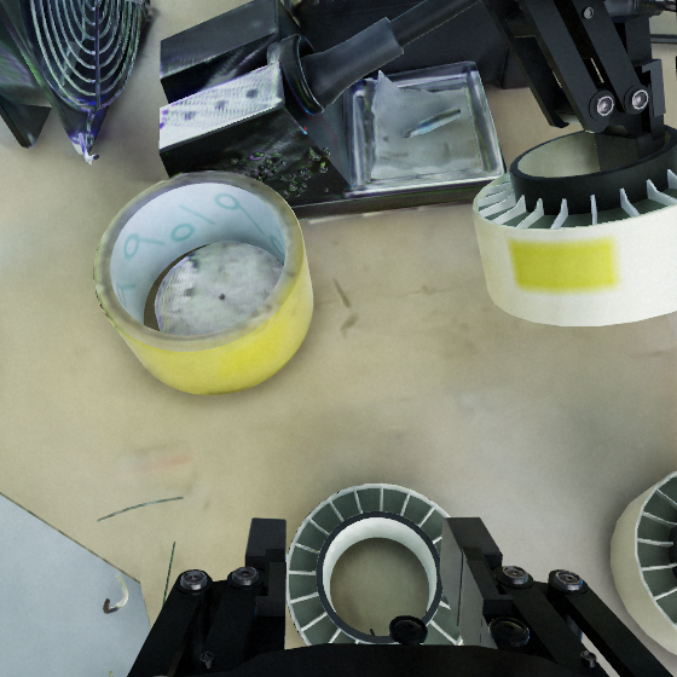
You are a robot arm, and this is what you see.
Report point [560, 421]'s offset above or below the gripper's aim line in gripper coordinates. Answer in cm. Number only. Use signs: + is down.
1.4
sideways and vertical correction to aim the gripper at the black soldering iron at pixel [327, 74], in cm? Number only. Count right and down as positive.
[-0.2, -12.9]
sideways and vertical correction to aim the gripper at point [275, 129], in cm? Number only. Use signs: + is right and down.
[-2.4, -10.5]
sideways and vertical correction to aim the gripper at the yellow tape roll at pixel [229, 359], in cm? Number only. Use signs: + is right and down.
[-4.3, -1.4]
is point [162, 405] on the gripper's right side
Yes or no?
no
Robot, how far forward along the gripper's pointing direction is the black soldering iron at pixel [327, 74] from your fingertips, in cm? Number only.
17.3
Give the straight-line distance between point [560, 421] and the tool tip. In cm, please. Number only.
16.1
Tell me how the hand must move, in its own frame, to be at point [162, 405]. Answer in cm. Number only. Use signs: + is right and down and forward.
[-7.5, 1.5, 15.2]
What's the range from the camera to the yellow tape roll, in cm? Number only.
28.5
